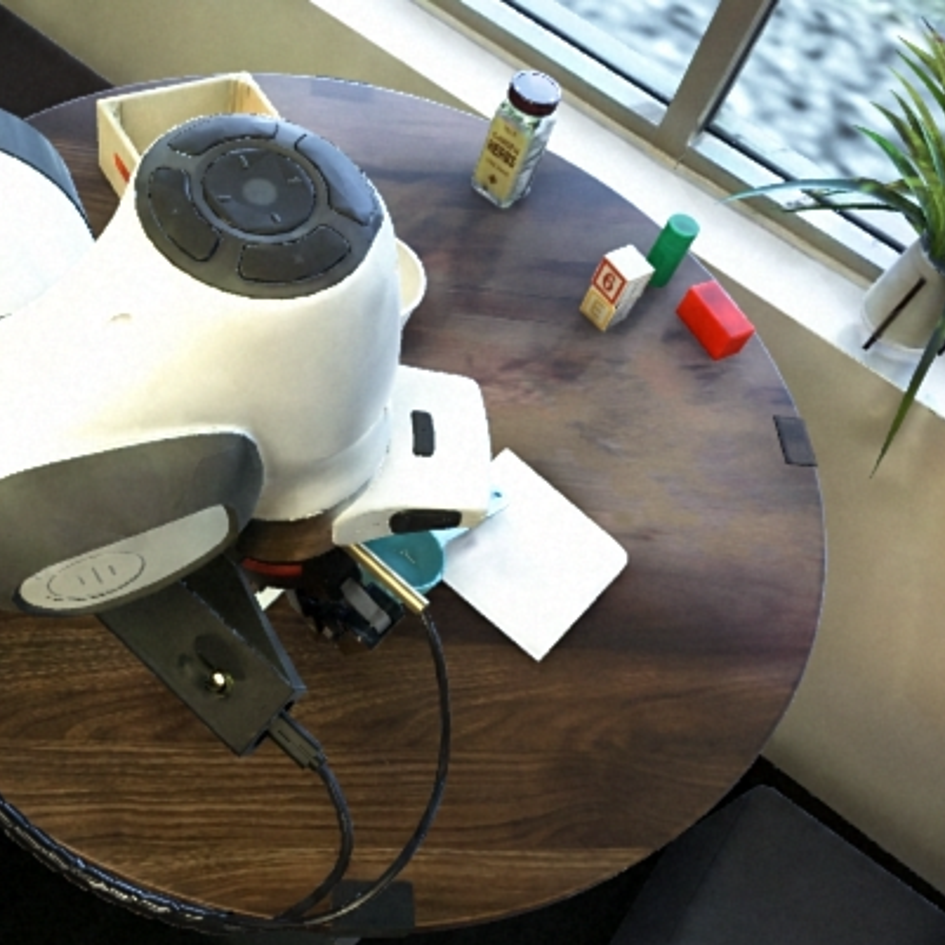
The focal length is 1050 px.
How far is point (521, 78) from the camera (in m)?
0.867
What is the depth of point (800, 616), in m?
0.782
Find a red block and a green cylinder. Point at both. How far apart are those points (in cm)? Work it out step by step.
Red block: at (717, 321), depth ≈ 87.8 cm
Green cylinder: at (672, 236), depth ≈ 88.3 cm
Offset in the image plane ≈ 8.1 cm
Depth offset = 88.3 - 87.8 = 0.5 cm
Distance = sqrt(offset in the image plane^2 + depth offset^2) = sqrt(8.1^2 + 0.5^2) = 8.1 cm
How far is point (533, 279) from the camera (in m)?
0.905
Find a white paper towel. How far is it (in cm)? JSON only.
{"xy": [566, 557], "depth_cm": 76.2}
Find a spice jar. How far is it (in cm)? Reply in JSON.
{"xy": [524, 152], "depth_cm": 88.7}
